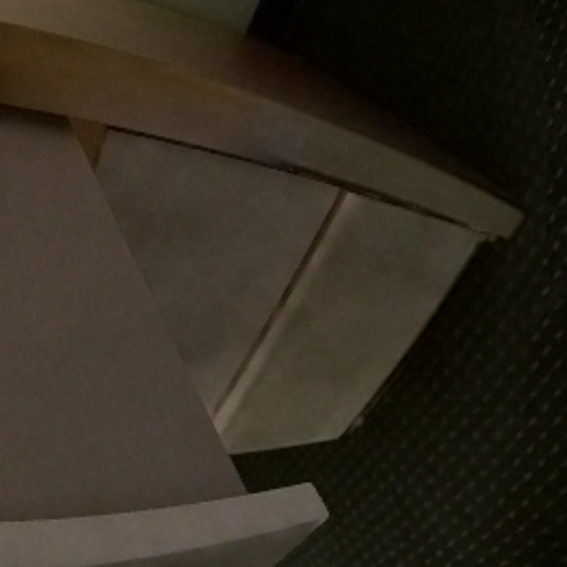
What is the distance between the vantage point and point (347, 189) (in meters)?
0.464

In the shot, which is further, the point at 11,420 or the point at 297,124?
the point at 297,124

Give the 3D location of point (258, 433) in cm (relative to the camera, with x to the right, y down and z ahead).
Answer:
(-2.9, 20.0, 66.8)

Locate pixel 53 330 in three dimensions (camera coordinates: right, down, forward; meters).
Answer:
(-0.072, 0.015, 0.149)

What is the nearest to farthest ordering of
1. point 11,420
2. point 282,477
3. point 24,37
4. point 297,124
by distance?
point 11,420 → point 24,37 → point 297,124 → point 282,477

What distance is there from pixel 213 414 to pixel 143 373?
1.503 feet

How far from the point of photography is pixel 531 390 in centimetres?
63.7

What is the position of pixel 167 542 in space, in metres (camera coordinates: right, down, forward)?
(-0.025, 0.061, 0.108)

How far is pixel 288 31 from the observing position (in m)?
1.077

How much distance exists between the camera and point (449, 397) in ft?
2.415

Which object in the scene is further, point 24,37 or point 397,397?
point 397,397

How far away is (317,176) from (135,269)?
0.259 meters

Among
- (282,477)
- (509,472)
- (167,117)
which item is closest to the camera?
(167,117)

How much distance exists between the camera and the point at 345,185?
453 mm

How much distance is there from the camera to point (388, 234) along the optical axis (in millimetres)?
530

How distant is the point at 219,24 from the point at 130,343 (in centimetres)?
101.7

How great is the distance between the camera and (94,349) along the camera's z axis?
152mm

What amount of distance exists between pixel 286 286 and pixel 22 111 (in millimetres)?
306

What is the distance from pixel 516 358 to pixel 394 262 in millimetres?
251

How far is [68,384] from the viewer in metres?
0.135

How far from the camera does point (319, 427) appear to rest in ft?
2.443

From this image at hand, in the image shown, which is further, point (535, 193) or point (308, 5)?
point (308, 5)

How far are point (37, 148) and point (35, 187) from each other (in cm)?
4.9
